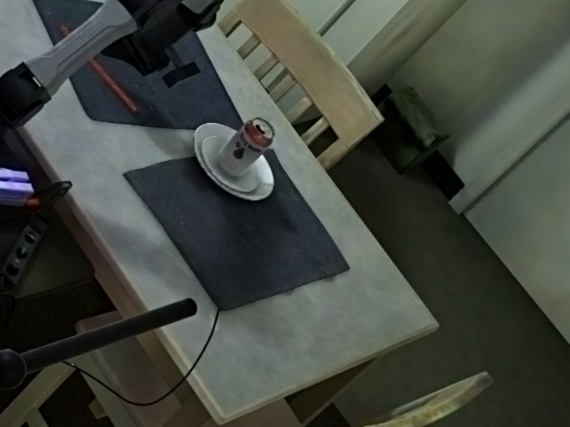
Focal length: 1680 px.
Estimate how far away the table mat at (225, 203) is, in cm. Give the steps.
Real size ≈ 33.1 cm
Endpoints: (194, 156), (284, 292)
Size in the image = sqrt((284 - 194)^2 + (292 - 156)^2) = 163 px
Depth = focal length * real size / size in the image = 1680 * 33.1 / 163 = 341.2 cm
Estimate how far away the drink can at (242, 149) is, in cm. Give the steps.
Real size ≈ 13.1 cm
Endpoints: (223, 171), (268, 122)
Size in the image = sqrt((268 - 223)^2 + (171 - 122)^2) = 67 px
Depth = focal length * real size / size in the image = 1680 * 13.1 / 67 = 328.5 cm
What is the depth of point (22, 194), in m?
2.899
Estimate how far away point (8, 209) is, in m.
2.904
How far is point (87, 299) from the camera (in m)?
4.047
